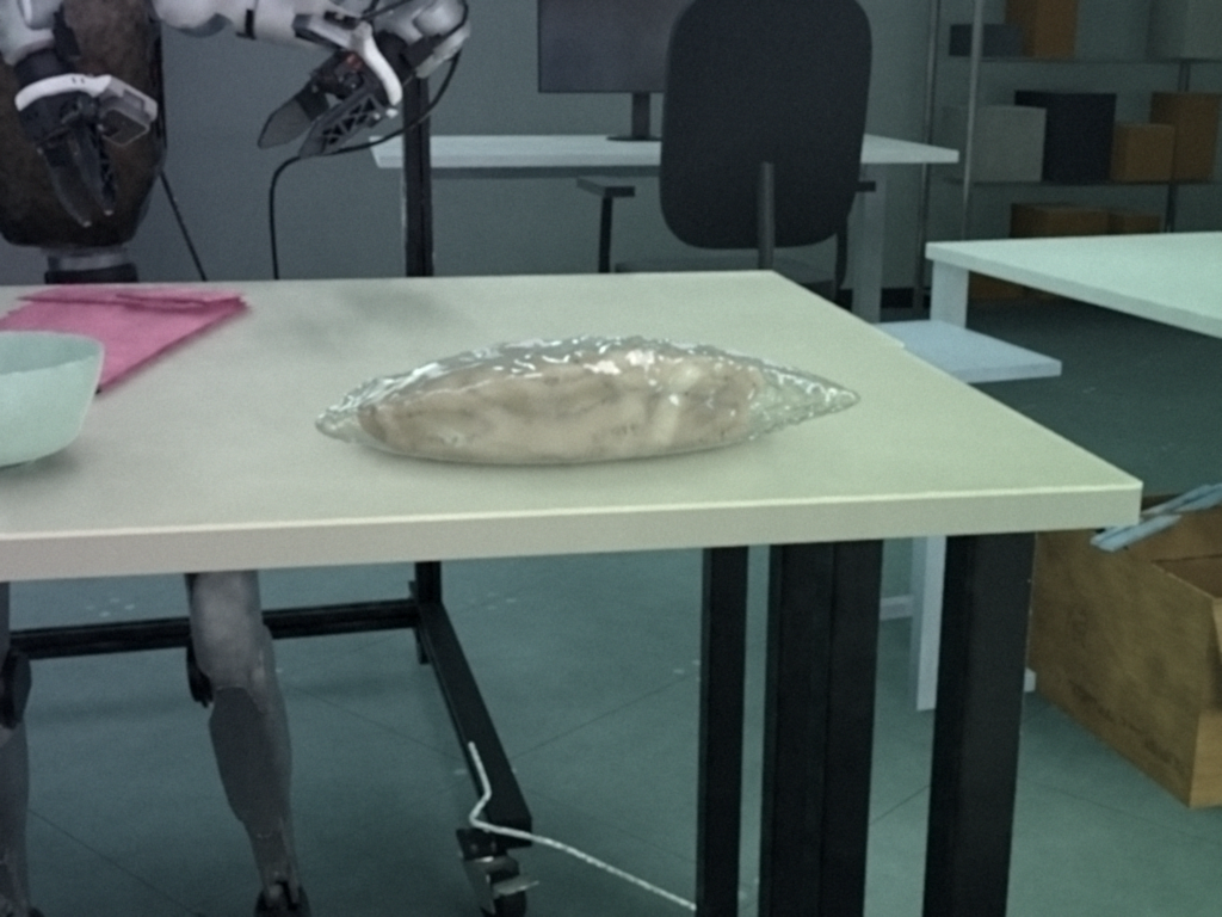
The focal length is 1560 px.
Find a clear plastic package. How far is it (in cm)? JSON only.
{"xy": [612, 383], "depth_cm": 86.6}
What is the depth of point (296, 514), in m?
0.787
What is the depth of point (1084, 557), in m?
2.347
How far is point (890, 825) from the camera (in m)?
2.080
